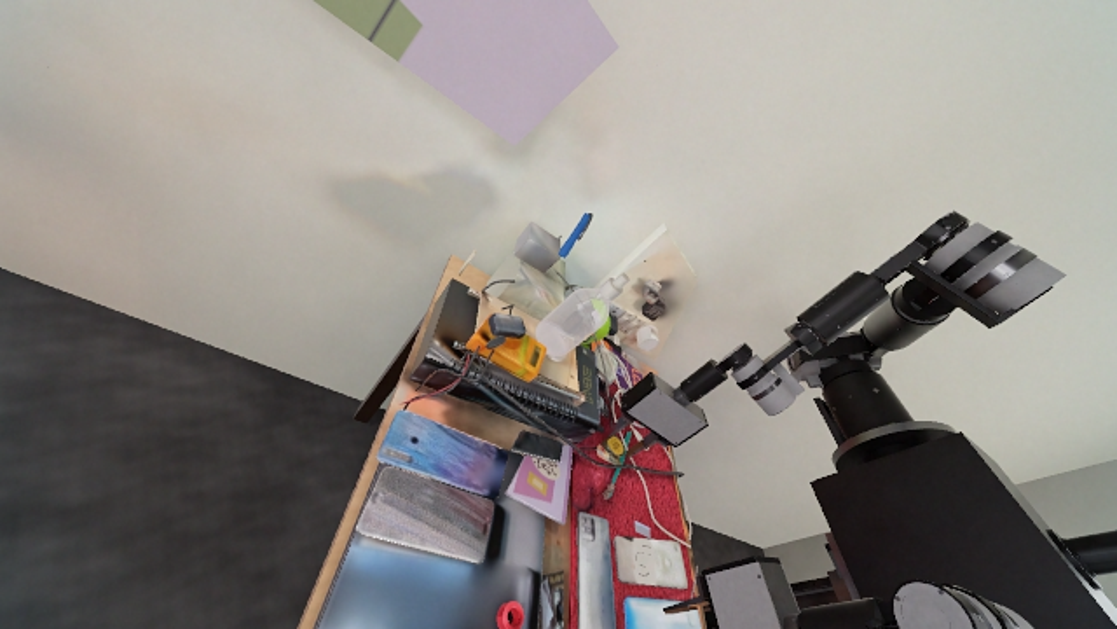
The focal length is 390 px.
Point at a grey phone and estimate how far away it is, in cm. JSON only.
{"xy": [447, 530], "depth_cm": 50.1}
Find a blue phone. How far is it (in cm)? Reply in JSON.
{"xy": [428, 442], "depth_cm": 55.3}
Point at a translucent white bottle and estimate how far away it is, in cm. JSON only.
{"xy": [578, 320], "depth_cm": 65.0}
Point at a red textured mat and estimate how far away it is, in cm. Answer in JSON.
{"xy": [627, 484], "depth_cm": 78.2}
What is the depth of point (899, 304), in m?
0.675
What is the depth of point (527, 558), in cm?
54.7
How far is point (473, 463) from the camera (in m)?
0.577
